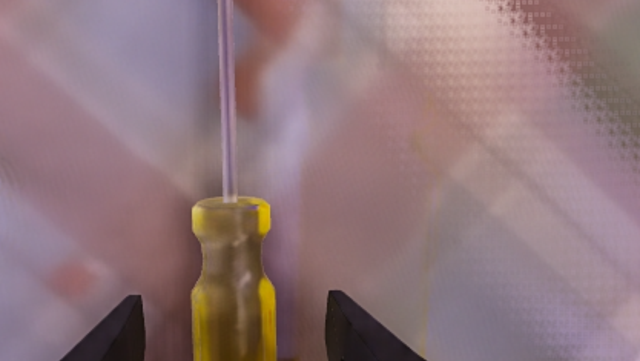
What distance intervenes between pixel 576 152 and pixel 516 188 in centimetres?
1.8

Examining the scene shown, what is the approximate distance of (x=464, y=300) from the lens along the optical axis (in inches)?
5.48

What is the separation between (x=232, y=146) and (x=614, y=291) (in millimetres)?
112

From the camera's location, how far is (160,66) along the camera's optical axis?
11.5 cm

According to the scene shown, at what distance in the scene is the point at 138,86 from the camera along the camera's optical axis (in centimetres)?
11.5

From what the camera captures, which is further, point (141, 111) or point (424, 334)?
point (424, 334)

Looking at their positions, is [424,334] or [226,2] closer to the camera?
[226,2]

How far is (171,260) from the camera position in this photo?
0.402ft

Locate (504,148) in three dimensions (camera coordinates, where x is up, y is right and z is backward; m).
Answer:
(0.009, 0.046, -0.135)

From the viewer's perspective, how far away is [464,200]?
0.14 metres

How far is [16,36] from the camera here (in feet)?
0.35

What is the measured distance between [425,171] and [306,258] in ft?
0.13

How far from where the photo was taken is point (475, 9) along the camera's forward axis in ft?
0.41

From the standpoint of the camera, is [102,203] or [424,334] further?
[424,334]

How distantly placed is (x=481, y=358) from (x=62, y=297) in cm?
11.2

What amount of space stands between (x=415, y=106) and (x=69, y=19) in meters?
0.09

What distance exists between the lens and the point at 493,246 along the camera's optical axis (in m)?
0.14

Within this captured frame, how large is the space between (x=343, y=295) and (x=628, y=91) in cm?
9.5

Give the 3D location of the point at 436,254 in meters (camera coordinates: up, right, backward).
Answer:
(-0.019, 0.029, -0.136)

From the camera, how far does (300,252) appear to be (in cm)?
12.9

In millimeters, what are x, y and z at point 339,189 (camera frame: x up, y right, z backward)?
(-2, 4, -128)
